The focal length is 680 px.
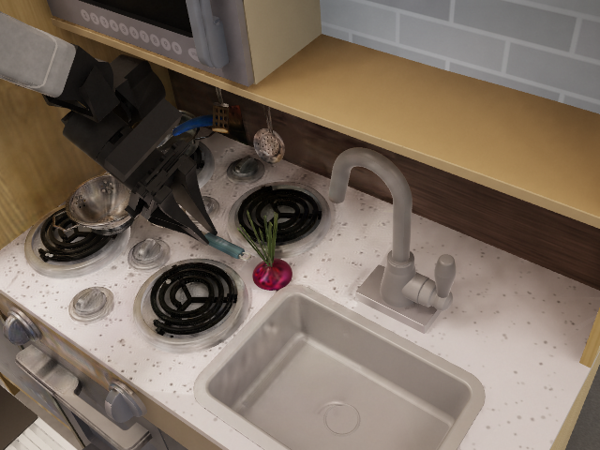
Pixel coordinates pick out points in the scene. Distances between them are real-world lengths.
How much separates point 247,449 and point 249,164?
1.386 ft

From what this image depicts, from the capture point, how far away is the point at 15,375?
1.26 m

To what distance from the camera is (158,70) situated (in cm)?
99.8

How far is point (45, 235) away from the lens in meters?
0.88

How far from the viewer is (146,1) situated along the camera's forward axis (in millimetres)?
699

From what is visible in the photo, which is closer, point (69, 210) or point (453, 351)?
point (453, 351)

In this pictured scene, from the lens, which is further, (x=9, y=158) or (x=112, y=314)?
(x=9, y=158)

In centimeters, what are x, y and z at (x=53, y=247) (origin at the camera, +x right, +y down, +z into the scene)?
(-31.1, 2.8, 85.6)

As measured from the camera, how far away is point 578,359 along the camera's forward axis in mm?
701

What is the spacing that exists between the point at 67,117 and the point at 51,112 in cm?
14.0

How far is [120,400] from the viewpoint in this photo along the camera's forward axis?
0.76m

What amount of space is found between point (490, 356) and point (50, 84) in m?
0.52

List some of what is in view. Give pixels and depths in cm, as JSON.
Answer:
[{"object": "silver colander", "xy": [104, 209], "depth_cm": 88.8}, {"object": "purple onion", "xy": [267, 278], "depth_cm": 79.5}, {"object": "faucet", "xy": [402, 219], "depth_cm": 67.1}, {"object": "tap lever", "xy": [445, 281], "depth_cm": 68.7}, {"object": "skimmer ladle", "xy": [271, 131], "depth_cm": 86.1}, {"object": "stove knob", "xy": [122, 407], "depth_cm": 76.7}]

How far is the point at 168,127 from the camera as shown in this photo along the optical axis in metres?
0.70

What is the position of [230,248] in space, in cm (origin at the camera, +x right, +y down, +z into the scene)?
(-8.4, 2.9, 81.1)

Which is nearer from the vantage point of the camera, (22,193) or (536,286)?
(536,286)

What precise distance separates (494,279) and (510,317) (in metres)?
0.06

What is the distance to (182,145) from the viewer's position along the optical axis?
0.75 m
